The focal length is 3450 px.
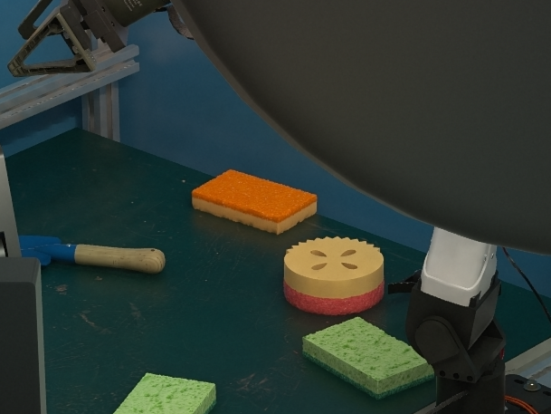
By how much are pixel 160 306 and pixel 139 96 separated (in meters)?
0.459

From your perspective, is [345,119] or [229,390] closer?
[345,119]

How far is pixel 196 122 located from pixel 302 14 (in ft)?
6.513

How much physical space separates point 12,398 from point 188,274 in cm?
166.2

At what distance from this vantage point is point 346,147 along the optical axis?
1789 mm

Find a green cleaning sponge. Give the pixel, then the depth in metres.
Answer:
[166, 403], 3.178 metres

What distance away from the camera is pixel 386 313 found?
338.6cm

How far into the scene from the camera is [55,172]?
3696 mm

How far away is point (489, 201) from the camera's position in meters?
1.810

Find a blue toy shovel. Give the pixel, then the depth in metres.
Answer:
(138, 263), 3.459 metres

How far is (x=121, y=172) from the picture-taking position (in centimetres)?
369.5

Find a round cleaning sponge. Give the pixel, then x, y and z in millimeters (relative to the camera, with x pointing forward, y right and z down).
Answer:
[328, 263], at (3403, 53, 55)

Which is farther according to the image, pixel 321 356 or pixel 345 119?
pixel 321 356

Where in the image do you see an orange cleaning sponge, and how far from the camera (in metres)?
(216, 194), 3.594 metres

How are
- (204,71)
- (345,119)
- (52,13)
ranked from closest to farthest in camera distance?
(345,119) < (52,13) < (204,71)

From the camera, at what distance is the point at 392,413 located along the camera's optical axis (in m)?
3.201

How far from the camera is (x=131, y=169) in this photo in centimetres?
370.1

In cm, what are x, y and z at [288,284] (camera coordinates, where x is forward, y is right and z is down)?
(340.2, 1.2, 7.6)

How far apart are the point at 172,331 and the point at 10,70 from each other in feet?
1.316

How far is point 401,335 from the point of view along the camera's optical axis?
3343mm

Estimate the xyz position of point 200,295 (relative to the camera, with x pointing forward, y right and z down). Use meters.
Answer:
(3.425, -0.075, 0.088)
